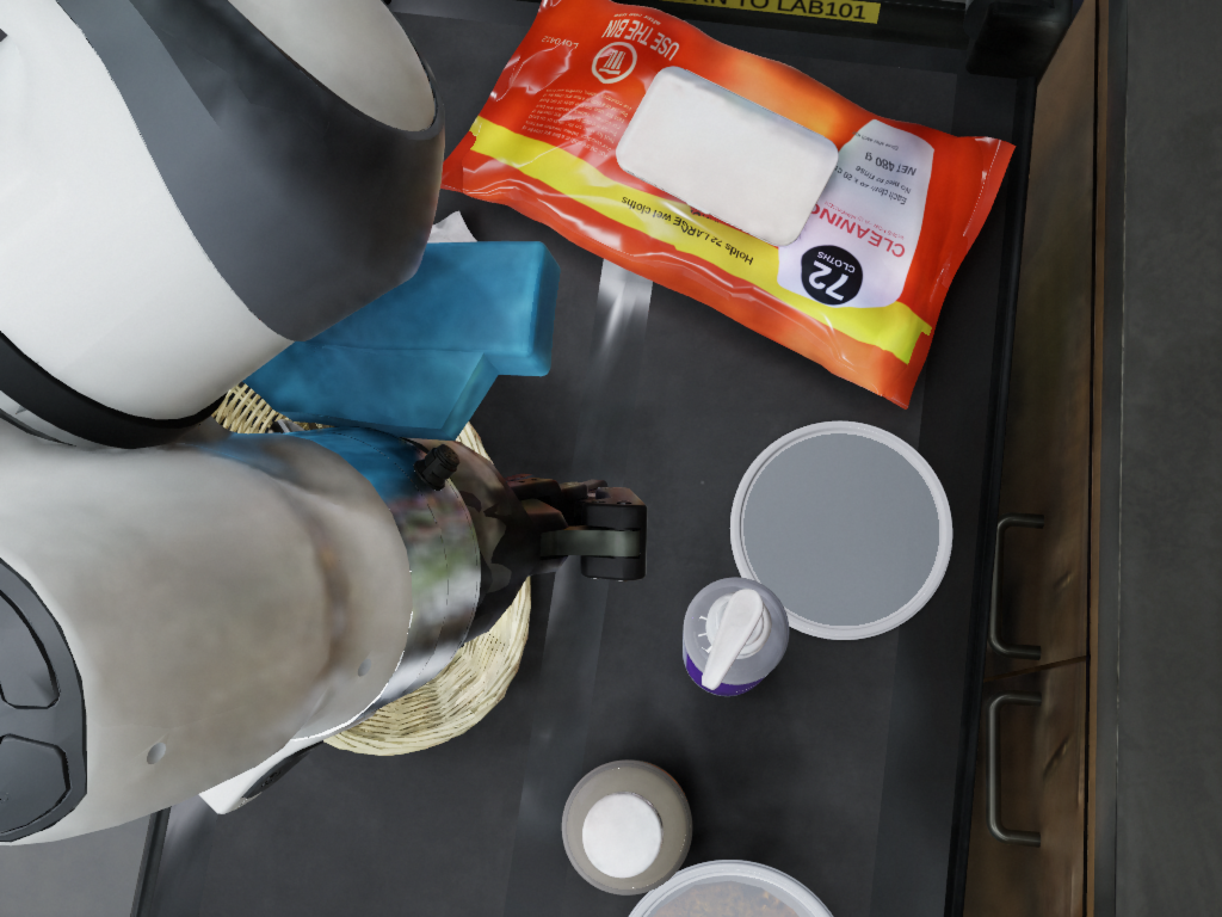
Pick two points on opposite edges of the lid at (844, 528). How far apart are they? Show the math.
Actual span ≈ 11.9 cm
Opposite edges: (766, 448), (921, 608)
Span in pixels = √((921 − 766)² + (608 − 448)²) = 223 px
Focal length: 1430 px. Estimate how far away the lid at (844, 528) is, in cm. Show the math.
Distance = focal length × actual span ÷ span in pixels = 1430 × 11.9 ÷ 223 = 76.3 cm
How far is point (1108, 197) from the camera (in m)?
0.808
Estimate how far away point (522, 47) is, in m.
0.822
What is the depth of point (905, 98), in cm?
83.3
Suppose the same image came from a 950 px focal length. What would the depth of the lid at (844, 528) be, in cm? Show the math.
Distance = focal length × actual span ÷ span in pixels = 950 × 11.9 ÷ 223 = 50.7 cm
